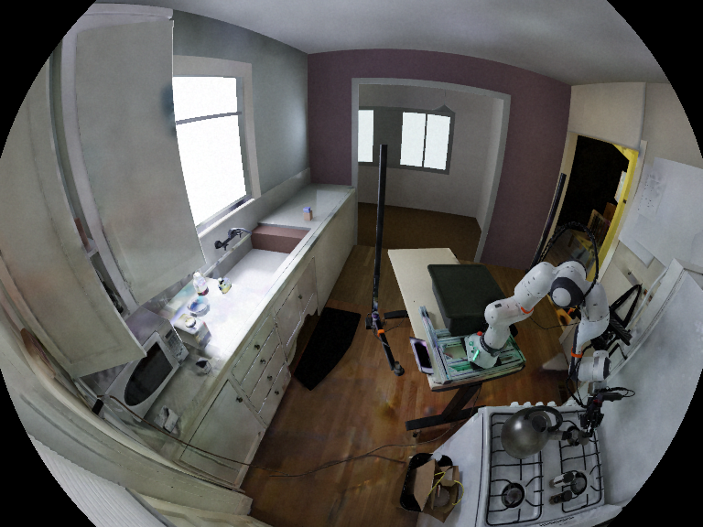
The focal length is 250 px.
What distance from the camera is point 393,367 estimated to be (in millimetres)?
784

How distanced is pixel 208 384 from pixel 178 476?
0.441 m

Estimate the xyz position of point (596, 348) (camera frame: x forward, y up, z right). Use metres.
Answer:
(1.347, -0.726, 2.098)

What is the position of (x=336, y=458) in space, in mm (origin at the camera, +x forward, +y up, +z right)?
(1341, -1311, -101)

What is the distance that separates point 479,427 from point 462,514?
375 millimetres

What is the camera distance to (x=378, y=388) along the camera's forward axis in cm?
182.8

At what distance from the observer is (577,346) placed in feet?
2.010

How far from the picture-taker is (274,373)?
61.33 inches

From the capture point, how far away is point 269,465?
1261 millimetres

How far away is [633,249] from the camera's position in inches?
42.47

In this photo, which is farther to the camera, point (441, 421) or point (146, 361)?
point (441, 421)

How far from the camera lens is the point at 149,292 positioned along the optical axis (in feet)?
2.808

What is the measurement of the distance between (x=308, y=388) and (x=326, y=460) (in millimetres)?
611

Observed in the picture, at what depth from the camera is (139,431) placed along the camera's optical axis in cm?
62.5

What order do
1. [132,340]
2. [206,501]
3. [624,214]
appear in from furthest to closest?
[624,214], [206,501], [132,340]

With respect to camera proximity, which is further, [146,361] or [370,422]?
[370,422]

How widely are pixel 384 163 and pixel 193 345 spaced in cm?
122.0
